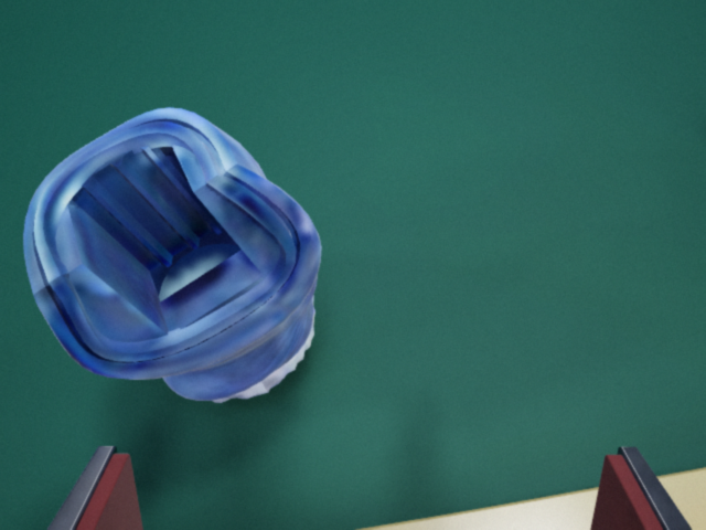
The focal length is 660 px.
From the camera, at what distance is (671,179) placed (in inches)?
12.31

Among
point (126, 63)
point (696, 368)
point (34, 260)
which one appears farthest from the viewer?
point (126, 63)

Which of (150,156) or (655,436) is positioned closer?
(150,156)

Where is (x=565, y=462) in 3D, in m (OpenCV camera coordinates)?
(0.088, 0.082, 0.273)

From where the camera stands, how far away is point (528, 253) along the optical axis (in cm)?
30.3

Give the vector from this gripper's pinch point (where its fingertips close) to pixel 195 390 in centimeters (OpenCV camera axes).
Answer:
(-6.1, -0.1, 10.7)

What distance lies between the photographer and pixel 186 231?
197 mm

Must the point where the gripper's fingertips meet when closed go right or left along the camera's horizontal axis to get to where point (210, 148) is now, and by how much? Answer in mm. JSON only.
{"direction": "left", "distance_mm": 38}

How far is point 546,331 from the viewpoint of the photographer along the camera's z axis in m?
0.291

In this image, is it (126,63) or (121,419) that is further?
(126,63)

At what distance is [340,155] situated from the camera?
1.061 feet

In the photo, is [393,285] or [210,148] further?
[393,285]

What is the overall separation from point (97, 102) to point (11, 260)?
91mm

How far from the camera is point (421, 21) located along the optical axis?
348 mm

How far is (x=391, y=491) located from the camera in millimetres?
271

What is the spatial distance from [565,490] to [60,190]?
22.1 cm

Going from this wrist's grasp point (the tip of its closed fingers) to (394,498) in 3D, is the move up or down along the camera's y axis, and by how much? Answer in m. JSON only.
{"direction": "down", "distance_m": 0.049}

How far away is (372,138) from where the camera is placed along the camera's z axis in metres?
0.326

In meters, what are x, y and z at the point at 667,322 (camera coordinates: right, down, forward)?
(0.139, 0.026, 0.290)

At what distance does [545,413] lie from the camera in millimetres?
279

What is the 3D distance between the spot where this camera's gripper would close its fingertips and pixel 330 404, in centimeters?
15.1

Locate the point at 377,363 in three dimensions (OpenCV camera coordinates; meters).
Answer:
(0.011, 0.043, 0.289)

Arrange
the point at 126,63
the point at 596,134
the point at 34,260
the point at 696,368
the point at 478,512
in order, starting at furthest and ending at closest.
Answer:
the point at 126,63 → the point at 596,134 → the point at 696,368 → the point at 478,512 → the point at 34,260

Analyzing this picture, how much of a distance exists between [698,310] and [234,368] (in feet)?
0.671

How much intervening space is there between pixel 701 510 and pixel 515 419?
0.255ft

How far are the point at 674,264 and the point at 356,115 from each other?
0.544 feet

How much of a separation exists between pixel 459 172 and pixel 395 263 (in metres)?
0.056
